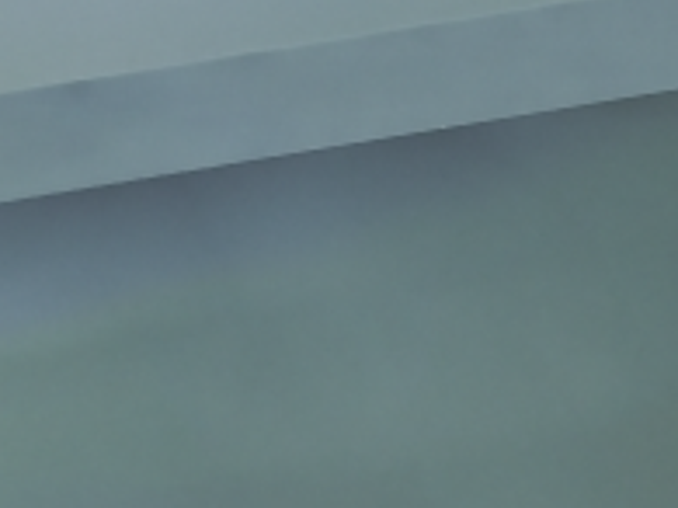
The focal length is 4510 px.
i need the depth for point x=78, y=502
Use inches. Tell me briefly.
36.2 inches.
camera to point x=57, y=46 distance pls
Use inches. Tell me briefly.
The camera is 23.3 inches from point x=57, y=46.
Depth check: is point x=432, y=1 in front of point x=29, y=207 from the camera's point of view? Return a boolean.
true
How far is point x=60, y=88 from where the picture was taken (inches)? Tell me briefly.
23.1 inches from the camera.
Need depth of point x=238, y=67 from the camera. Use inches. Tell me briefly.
It's about 23.4 inches away.
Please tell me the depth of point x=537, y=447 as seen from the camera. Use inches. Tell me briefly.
That's 37.0 inches.
